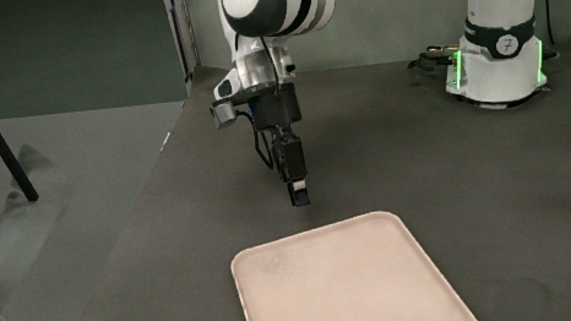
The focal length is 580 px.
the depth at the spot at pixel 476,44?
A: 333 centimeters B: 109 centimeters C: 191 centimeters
B
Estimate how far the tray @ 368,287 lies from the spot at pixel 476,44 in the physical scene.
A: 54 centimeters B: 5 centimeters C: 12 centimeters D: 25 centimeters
A
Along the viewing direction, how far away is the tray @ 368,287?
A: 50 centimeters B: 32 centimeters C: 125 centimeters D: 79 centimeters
D
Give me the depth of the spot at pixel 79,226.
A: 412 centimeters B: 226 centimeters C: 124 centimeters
B
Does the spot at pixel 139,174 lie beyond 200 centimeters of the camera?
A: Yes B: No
A
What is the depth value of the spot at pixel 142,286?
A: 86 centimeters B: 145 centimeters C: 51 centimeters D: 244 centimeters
A
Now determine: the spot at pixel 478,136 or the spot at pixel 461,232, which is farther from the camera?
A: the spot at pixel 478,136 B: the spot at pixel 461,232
A
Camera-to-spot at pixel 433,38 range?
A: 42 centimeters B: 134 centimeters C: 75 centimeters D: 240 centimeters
B
